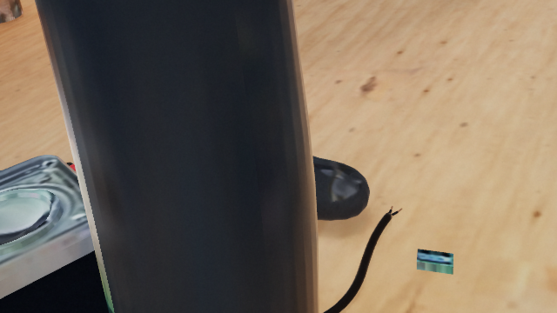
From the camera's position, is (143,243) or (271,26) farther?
(143,243)

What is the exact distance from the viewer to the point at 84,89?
0.204m

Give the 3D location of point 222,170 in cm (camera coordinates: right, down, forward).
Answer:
(-1.5, 0.4, 21.2)

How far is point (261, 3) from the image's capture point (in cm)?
19.8

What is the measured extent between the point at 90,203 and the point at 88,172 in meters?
0.013

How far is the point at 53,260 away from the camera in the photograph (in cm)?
28.5

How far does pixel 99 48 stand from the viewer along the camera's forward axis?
0.194 meters

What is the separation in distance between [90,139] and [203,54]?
4.4 cm

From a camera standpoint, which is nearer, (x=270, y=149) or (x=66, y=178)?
(x=270, y=149)

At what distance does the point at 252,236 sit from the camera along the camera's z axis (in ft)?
0.741

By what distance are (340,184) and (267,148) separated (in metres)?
0.170

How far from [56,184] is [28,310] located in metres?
0.061

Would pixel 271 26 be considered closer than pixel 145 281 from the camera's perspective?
Yes

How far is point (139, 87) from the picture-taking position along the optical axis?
19.7cm

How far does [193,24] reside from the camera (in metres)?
0.190

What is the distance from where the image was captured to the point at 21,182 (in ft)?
1.086

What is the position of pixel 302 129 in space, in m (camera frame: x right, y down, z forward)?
(0.007, -0.008, 0.230)

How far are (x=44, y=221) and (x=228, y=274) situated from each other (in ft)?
0.337

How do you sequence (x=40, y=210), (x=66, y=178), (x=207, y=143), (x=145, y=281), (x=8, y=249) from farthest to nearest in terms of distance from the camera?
(x=66, y=178) > (x=40, y=210) > (x=8, y=249) > (x=145, y=281) > (x=207, y=143)

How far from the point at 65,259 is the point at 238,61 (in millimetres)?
129

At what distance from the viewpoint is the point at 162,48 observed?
19.1 centimetres

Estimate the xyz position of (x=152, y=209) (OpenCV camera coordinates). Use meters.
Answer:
(-0.035, 0.015, 0.216)

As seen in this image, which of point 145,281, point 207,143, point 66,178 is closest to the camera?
point 207,143
